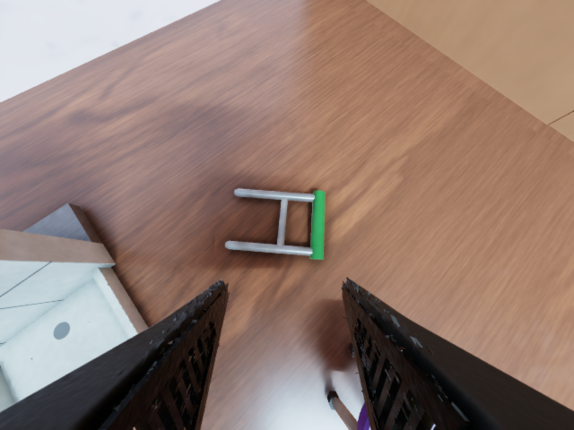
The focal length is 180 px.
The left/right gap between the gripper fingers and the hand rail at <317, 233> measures 0.027 meters to the right.
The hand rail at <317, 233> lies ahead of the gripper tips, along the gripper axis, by 0.071 meters.
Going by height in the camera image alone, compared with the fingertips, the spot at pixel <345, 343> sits lower.
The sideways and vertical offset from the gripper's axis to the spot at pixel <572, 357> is 0.228 meters to the right and 0.092 meters down.
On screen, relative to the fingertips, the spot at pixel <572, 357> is lower.
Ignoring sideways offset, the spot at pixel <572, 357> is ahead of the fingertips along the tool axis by 0.022 meters.
